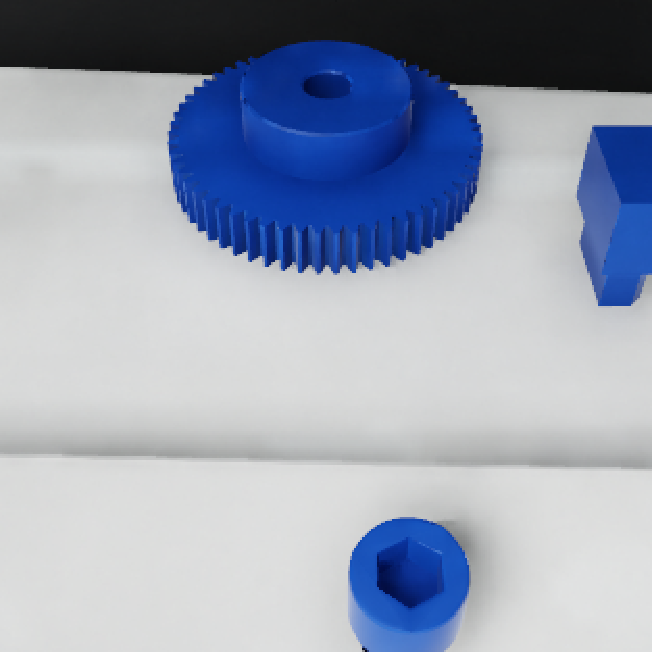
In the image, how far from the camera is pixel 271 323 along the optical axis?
0.518ft

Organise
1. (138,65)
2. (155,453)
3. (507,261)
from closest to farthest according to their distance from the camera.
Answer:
(155,453) → (507,261) → (138,65)

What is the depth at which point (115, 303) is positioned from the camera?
0.161 m

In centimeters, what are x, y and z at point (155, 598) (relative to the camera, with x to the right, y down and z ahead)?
(-1.9, 3.1, 11.2)

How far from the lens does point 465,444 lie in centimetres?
14.1

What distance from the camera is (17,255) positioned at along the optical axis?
17.0 cm

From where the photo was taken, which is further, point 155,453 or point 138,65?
point 138,65

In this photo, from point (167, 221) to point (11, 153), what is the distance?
0.132 feet

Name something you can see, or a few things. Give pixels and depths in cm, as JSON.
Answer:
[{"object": "blue screw", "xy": [409, 592], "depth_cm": 10.1}, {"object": "large blue gear", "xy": [298, 161], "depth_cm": 16.5}]

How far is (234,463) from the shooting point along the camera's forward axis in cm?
12.4

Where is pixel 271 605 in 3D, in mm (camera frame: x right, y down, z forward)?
(-6, 32, 111)

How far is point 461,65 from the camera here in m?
0.224

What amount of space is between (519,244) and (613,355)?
0.098ft

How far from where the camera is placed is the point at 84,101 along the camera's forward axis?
0.202 meters

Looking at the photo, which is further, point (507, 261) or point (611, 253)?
point (507, 261)

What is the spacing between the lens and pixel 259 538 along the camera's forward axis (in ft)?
0.382

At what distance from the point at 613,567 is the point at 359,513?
0.032 metres

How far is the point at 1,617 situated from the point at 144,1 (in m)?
0.181
